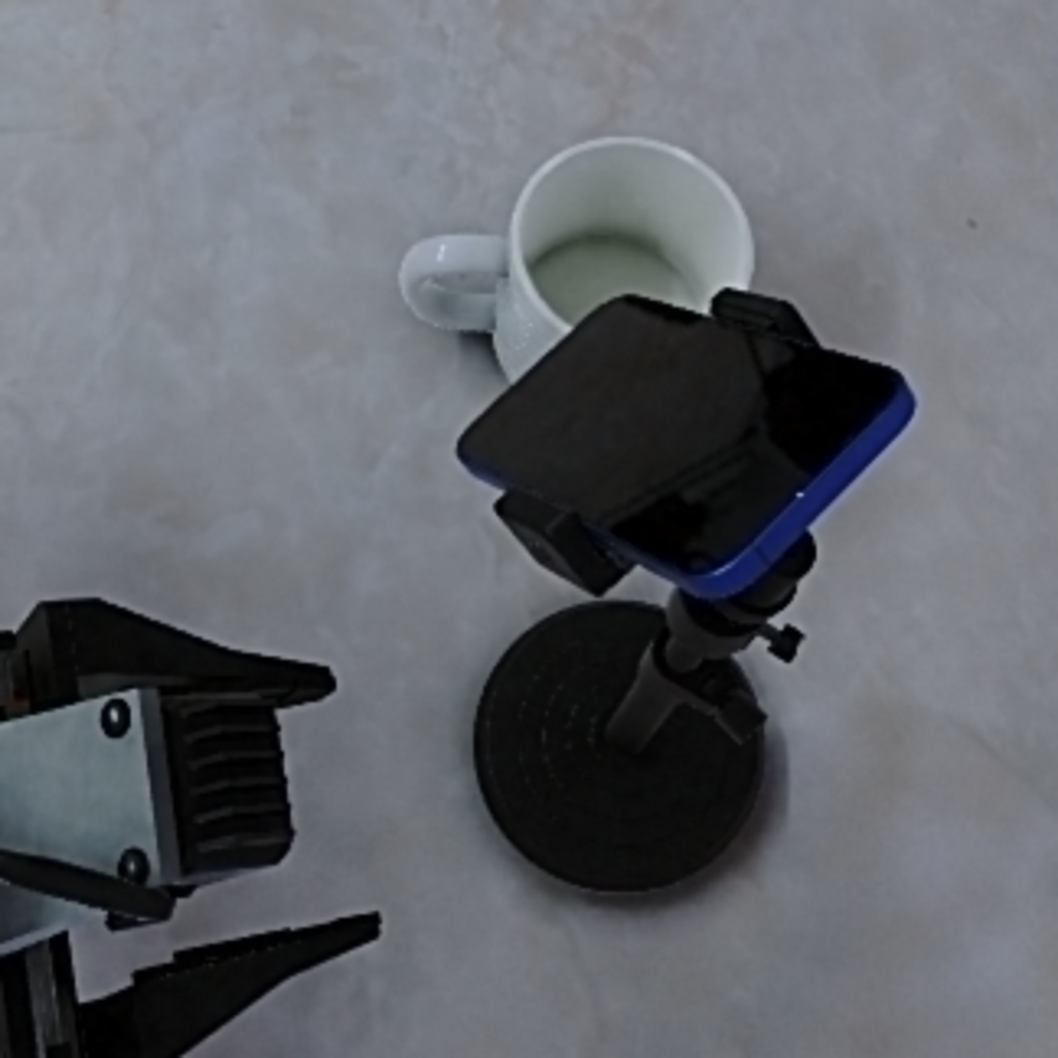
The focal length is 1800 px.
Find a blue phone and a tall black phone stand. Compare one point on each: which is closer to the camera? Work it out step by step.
Blue phone: pixel (729, 481), depth: about 42.2 cm
Tall black phone stand: pixel (605, 703), depth: about 69.6 cm
Depths: 42.2 < 69.6
Closer: blue phone
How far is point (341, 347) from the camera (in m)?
0.753
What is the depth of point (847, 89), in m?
0.845
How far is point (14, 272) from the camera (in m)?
0.741
